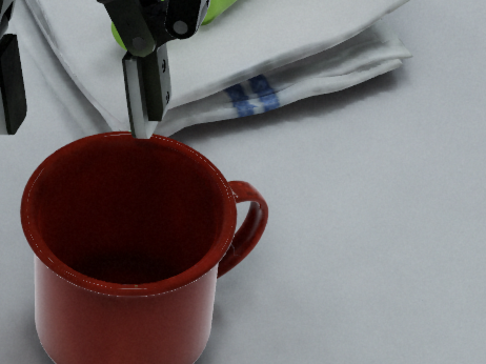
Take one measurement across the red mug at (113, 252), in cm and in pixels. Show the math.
Real size ~ 9.4 cm
Edges: (20, 205), (213, 303)
Size in the image = sqrt((213 - 20)**2 + (303 - 205)**2) = 216 px
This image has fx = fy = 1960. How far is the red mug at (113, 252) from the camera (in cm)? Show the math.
Distance from the camera = focal length * real size / size in the image = 1960 * 9.4 / 216 = 85.3 cm
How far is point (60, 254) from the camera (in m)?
0.889
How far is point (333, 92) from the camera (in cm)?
98.1
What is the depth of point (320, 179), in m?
0.943
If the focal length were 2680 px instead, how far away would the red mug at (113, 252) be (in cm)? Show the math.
Distance from the camera = focal length * real size / size in the image = 2680 * 9.4 / 216 = 116.6 cm
